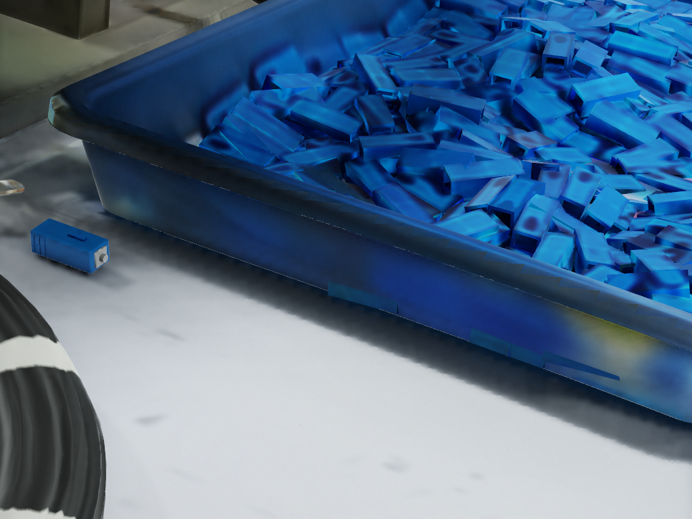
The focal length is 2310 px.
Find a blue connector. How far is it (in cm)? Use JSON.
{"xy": [68, 242], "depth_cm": 65.7}
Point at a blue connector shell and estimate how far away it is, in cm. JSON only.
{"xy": [472, 105], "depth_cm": 74.3}
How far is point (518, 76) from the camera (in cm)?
78.1
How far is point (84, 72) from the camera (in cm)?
76.9
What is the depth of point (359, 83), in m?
0.766
